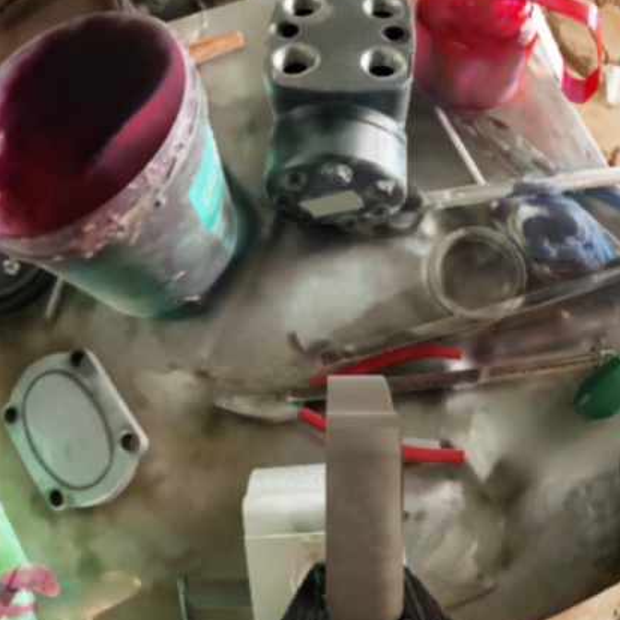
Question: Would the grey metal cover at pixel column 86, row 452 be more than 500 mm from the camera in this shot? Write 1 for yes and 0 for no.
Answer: 0

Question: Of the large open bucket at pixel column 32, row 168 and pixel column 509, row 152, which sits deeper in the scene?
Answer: Of the large open bucket at pixel column 32, row 168 and pixel column 509, row 152, the one farther from the camera is pixel column 509, row 152.

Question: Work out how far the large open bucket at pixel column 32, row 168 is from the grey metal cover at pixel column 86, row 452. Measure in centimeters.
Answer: Going straight from the large open bucket at pixel column 32, row 168 to the grey metal cover at pixel column 86, row 452 covers 17 cm.

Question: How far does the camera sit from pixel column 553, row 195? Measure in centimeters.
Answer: Seen from the camera, pixel column 553, row 195 lies at a depth of 31 cm.

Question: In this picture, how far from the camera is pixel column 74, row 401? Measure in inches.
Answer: From the viewpoint of this photo, pixel column 74, row 401 is 12 in away.

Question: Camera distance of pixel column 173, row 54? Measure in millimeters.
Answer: The range from the camera to pixel column 173, row 54 is 226 mm.

